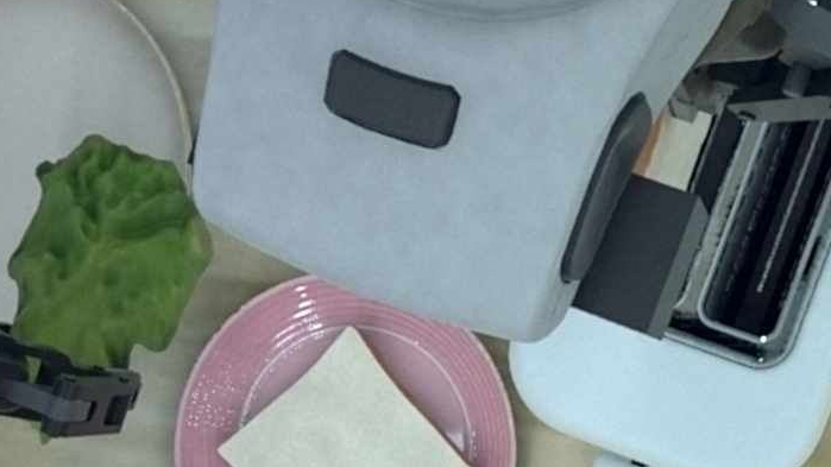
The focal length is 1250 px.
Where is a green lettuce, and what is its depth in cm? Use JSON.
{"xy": [87, 260], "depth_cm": 62.1}
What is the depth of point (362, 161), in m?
0.19
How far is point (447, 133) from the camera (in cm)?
18.6
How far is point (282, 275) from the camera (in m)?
0.70
